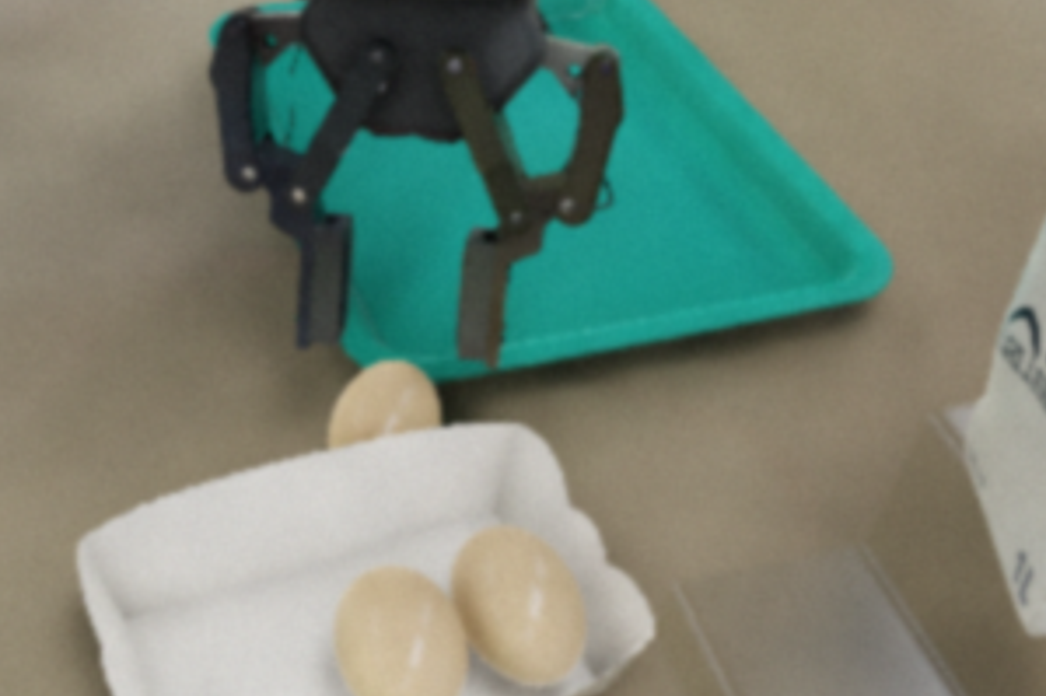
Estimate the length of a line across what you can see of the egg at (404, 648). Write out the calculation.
Real span: about 4.2 cm
Opposite edges: (336, 648), (468, 648)
Span in the image = 468 - 336 = 132 px
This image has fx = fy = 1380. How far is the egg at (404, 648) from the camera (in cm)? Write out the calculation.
Distance = focal length * real span / span in the image = 1380 * 4.2 / 132 = 43.9 cm
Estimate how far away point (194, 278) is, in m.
0.63
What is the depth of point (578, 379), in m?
0.59
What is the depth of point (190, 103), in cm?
74.8
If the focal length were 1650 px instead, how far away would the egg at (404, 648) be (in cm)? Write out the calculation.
Distance = focal length * real span / span in the image = 1650 * 4.2 / 132 = 52.5 cm
